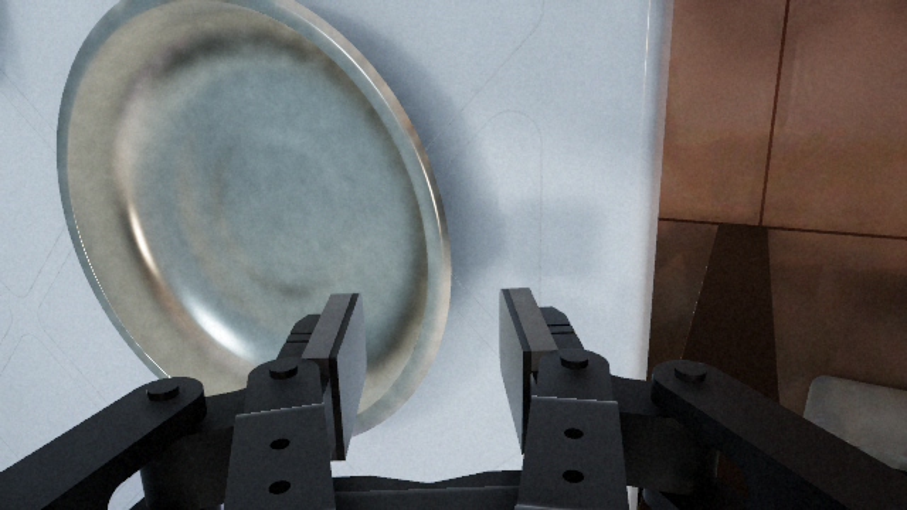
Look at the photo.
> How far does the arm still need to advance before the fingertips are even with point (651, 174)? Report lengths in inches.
2.2in
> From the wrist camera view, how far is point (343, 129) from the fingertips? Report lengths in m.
0.106m
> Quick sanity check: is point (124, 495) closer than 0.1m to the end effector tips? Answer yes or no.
no
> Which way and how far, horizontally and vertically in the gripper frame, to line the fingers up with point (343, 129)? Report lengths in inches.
left: 1.2in, up: 1.5in
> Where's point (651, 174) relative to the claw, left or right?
right
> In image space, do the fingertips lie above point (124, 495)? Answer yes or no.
yes
